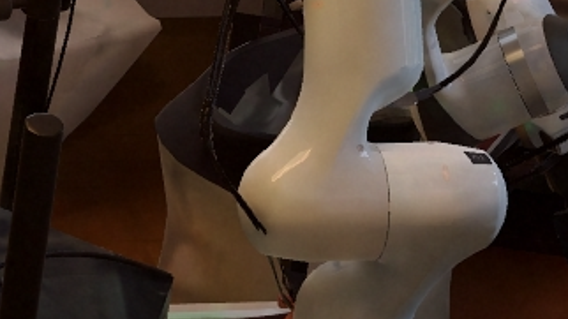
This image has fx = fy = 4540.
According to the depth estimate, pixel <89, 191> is 6.03 m from the camera.
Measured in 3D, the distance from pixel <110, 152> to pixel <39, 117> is 2.41 m.
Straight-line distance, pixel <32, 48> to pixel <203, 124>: 0.31 m.
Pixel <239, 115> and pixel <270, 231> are 1.47 m apart.
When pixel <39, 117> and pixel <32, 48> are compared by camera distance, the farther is pixel <32, 48>.
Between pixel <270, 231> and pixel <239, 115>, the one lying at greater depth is pixel <239, 115>.
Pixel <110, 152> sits 6.10 m from the camera.
